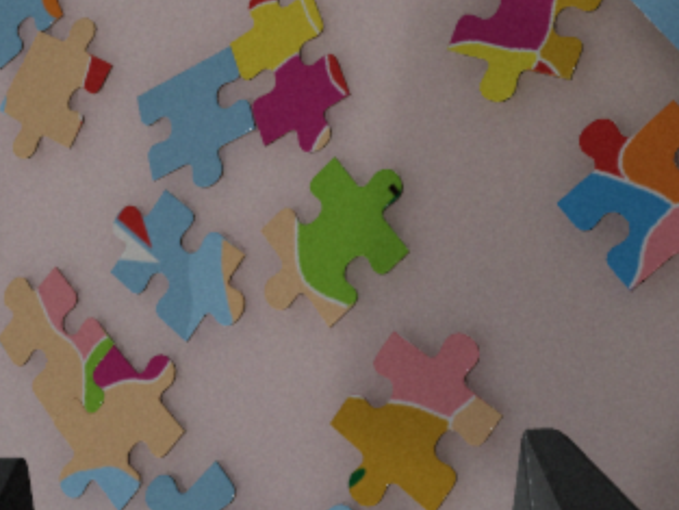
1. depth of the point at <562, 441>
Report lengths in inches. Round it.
4 in.
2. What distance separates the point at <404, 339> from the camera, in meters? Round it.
0.25 m.
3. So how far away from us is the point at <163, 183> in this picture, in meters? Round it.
0.29 m.
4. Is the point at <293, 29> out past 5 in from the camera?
Yes.
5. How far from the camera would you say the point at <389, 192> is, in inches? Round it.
10 in.
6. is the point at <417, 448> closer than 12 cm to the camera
No.
